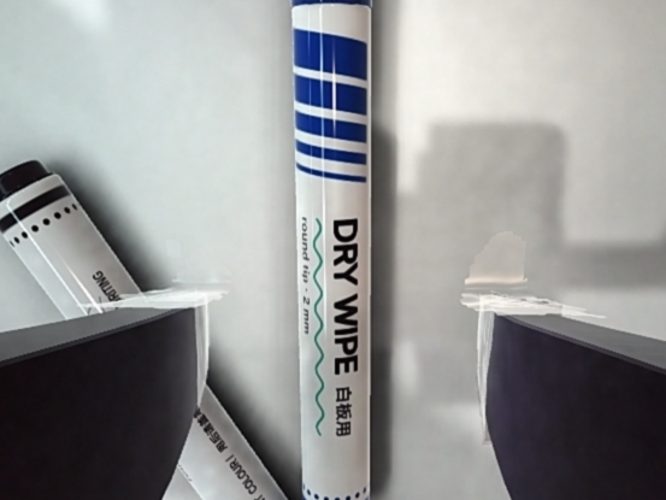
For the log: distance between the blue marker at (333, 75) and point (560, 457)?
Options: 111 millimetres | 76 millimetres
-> 76 millimetres
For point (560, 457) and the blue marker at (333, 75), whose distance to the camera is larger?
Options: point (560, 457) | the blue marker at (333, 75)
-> the blue marker at (333, 75)
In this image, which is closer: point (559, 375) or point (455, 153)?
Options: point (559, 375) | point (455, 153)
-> point (559, 375)
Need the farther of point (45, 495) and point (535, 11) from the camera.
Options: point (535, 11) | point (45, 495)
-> point (535, 11)
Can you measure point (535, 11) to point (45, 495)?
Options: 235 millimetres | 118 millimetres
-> 118 millimetres
